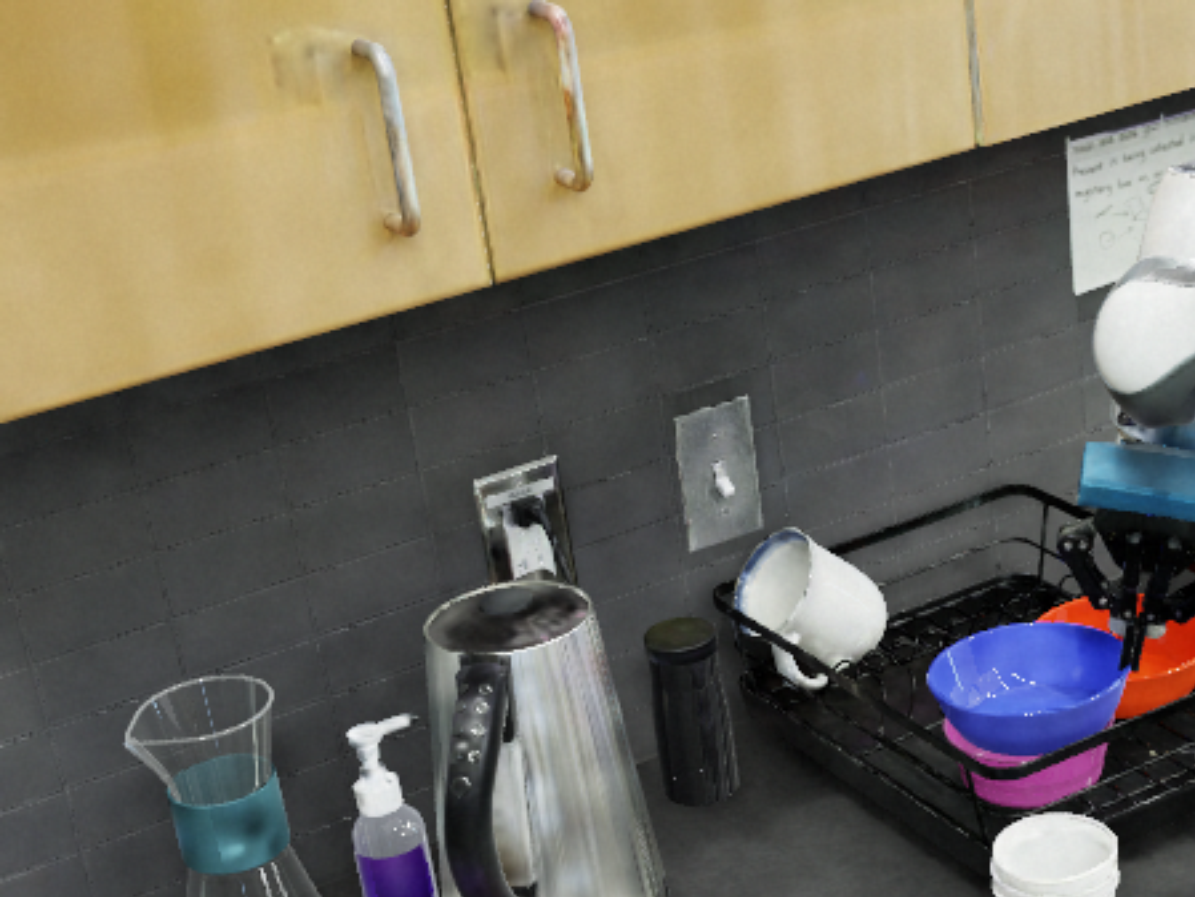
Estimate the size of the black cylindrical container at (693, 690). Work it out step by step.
True size: about 14.3 cm
Opposite edges: (677, 618), (704, 806)
Apparent size = sqrt((704 - 677)^2 + (806 - 618)^2) = 190 px
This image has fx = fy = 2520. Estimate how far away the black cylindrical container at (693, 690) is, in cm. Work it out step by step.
Depth = focal length * true size / apparent size = 2520 * 14.3 / 190 = 189.7 cm
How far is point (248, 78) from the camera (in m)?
1.322
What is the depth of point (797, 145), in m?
1.522
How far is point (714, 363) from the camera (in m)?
1.890
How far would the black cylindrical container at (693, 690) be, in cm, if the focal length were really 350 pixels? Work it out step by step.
Depth = focal length * true size / apparent size = 350 * 14.3 / 190 = 26.3 cm
